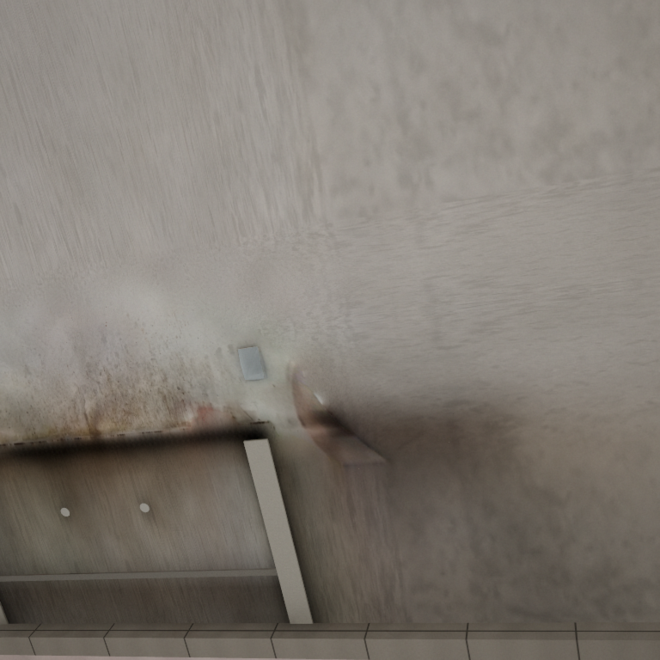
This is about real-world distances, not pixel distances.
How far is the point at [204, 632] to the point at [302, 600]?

0.47 m.

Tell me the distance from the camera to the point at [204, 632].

3.15 m.

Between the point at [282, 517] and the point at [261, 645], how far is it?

0.58 m.

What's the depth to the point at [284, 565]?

3.00 m.

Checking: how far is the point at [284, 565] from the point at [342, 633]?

0.35 m.

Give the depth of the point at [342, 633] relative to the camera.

2.96 m.

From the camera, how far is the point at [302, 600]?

3.03 m.

